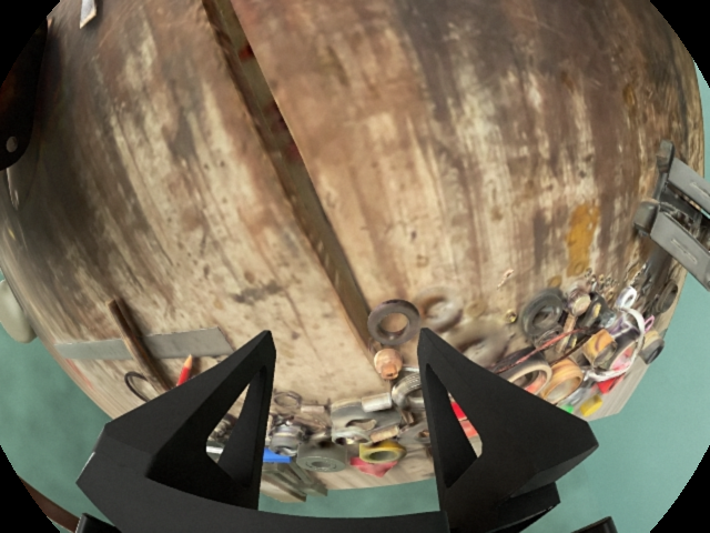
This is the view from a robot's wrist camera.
### Of the two, the grey bracket located at 649,219 and the brown rod located at 135,349, which is closest to the camera?
A: the brown rod
B: the grey bracket
B: the grey bracket

### Please compute the straight-line distance between the brown rod located at 135,349 and the grey bracket located at 649,219.
A: 20 cm
B: 39 cm
B: 39 cm

### Estimate the distance between the camera and the small washer located at 404,305.
A: 47 cm
B: 14 cm
C: 21 cm
D: 32 cm
B: 14 cm

### How much distance separates the camera from pixel 635,288?
A: 24 cm
B: 14 cm
B: 14 cm

### Could you tell me how far apart the small washer located at 404,305 and the steel ruler located at 171,347 really are?
A: 17 cm
B: 9 cm
A: 17 cm

